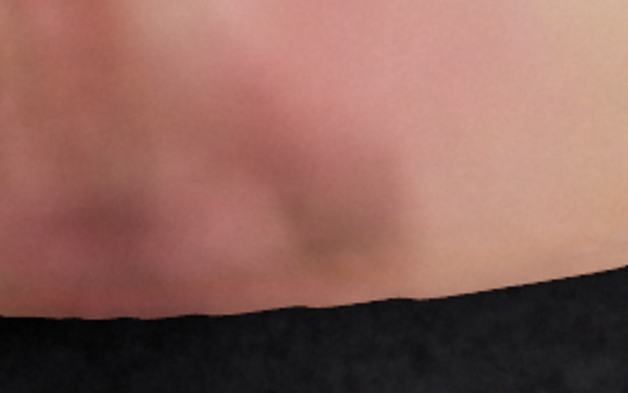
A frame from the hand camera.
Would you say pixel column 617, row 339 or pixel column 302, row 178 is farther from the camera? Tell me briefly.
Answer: Pixel column 617, row 339, by depth.
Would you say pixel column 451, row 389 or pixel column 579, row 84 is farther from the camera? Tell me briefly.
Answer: Pixel column 451, row 389, by depth.
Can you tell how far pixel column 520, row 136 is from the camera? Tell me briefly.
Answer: It's about 14.2 centimeters away.
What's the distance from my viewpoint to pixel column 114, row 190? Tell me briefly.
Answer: Estimated at 13.9 centimeters.
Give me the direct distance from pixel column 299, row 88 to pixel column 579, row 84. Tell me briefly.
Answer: Around 3.0 centimeters.
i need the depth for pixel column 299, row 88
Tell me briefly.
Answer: It's roughly 13.4 centimeters from the lens.
